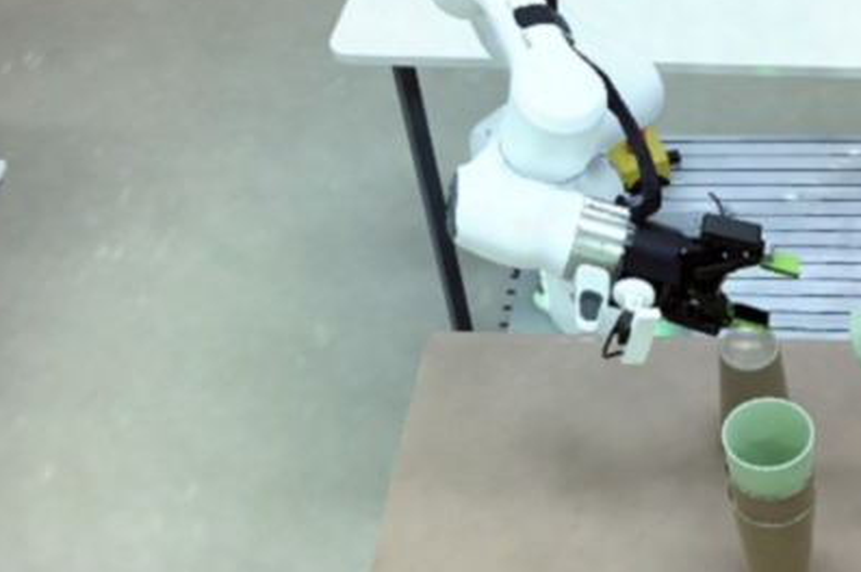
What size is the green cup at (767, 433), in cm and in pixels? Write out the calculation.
Actual span: about 9.9 cm
Edge pixels: (767, 398), (767, 496)
Span in the image = 496 - 398 = 98 px
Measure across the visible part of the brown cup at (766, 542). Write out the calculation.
Actual span: about 7.5 cm
Edge pixels: (739, 542), (812, 544)
Span in the image = sqrt((812 - 739)^2 + (544 - 542)^2) = 73 px
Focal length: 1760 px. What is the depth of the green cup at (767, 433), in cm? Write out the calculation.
Distance from the camera = focal length * actual span / span in the image = 1760 * 9.9 / 98 = 177.8 cm
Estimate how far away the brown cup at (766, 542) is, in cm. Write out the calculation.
Distance from the camera = focal length * actual span / span in the image = 1760 * 7.5 / 73 = 180.8 cm
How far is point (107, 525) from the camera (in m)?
3.270
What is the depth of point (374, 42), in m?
2.705
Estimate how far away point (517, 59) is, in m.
1.711
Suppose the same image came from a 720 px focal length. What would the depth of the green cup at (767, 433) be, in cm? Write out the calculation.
Distance from the camera = focal length * actual span / span in the image = 720 * 9.9 / 98 = 72.7 cm
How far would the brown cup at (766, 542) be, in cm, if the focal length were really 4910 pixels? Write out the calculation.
Distance from the camera = focal length * actual span / span in the image = 4910 * 7.5 / 73 = 504.5 cm
